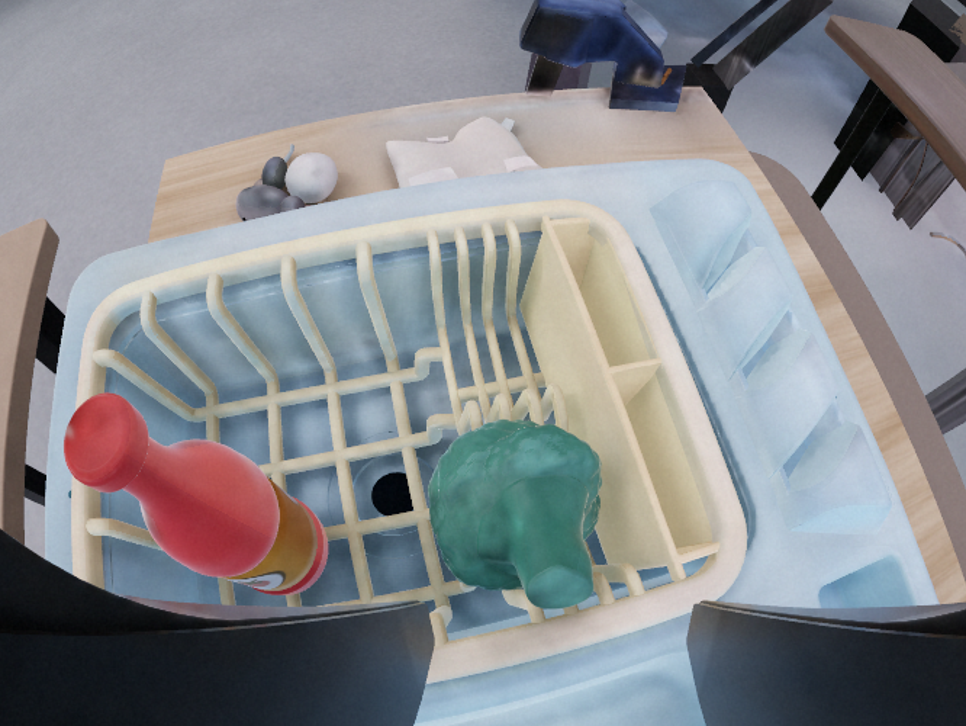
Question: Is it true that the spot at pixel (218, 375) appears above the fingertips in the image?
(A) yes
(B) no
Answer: A

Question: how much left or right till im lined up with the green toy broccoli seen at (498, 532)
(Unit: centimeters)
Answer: 1.5 centimeters left

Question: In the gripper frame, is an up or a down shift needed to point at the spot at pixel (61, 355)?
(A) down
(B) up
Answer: B

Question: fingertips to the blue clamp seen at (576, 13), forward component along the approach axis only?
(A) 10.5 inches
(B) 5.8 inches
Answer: A

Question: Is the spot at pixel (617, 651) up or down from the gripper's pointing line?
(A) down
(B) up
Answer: A

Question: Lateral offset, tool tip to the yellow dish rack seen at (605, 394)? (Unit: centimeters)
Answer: 1.2 centimeters right

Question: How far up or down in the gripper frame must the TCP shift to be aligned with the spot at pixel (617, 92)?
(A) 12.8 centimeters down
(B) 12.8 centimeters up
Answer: B

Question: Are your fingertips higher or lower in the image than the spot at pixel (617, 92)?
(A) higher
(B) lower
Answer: B

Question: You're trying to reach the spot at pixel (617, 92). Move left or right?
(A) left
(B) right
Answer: B

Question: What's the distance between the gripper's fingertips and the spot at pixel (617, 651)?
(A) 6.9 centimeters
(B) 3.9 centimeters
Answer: B

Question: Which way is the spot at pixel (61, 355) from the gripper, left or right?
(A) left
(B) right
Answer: A

